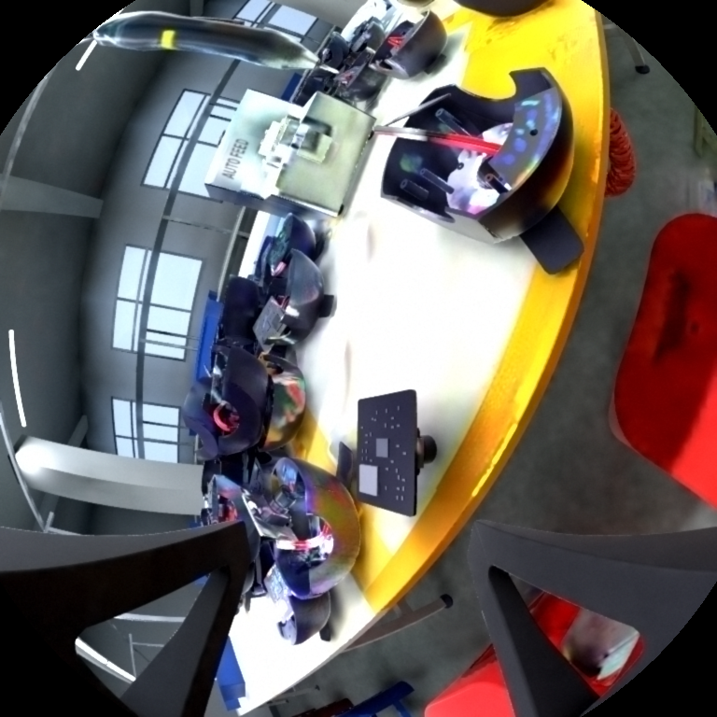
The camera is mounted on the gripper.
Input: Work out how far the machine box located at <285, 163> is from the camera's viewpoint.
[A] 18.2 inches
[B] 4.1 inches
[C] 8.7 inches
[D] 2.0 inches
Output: C
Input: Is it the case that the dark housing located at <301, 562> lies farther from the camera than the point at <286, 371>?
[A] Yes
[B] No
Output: B
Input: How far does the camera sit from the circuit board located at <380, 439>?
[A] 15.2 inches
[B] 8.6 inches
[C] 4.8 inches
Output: C
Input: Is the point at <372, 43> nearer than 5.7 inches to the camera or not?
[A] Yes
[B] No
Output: B
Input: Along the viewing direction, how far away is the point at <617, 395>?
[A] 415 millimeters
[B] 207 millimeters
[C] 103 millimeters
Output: B
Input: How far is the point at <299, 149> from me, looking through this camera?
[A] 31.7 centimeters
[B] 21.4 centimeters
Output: B
